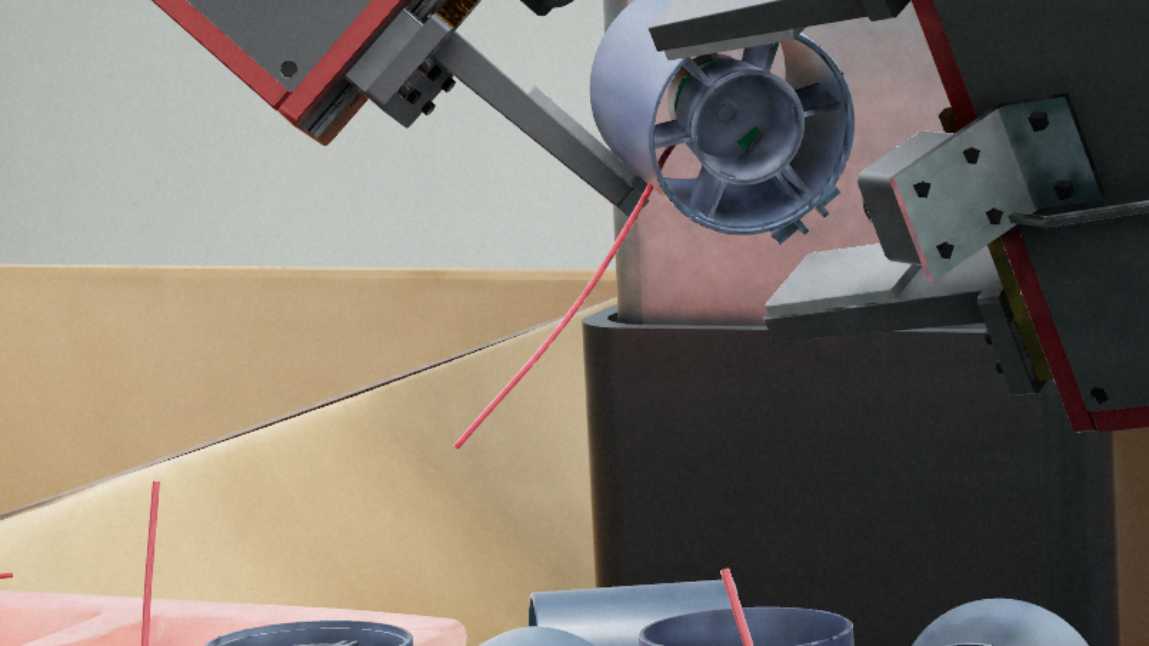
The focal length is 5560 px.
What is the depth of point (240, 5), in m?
1.418
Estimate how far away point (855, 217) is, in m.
1.636
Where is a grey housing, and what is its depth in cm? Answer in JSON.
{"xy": [729, 100], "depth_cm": 138.5}
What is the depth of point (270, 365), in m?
2.244
